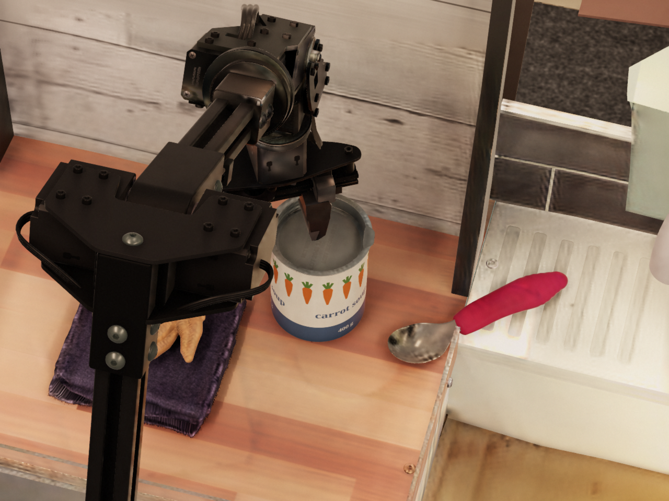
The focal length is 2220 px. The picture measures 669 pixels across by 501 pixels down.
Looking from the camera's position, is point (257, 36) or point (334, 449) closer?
point (257, 36)

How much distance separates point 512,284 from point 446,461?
13.5cm

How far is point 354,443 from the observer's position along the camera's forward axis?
4.547 ft

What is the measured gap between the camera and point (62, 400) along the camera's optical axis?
4.580 feet

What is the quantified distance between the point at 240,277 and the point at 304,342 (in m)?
0.467

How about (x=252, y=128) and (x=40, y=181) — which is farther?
(x=40, y=181)

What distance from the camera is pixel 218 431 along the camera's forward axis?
1388mm

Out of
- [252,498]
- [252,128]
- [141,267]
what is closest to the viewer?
[141,267]

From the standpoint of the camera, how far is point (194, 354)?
55.22 inches

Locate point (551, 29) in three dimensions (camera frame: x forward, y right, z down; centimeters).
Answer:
(228.4, 22.3, -22.7)

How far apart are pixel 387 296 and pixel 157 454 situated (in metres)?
0.189

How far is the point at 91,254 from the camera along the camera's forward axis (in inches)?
38.40

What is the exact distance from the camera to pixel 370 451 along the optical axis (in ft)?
4.536

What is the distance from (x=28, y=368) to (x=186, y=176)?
17.20 inches

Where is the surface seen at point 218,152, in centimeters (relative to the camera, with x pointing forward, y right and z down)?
(104.1, -5.4, -4.6)

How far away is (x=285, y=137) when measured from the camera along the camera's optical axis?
126.9cm

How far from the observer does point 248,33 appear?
46.54 inches
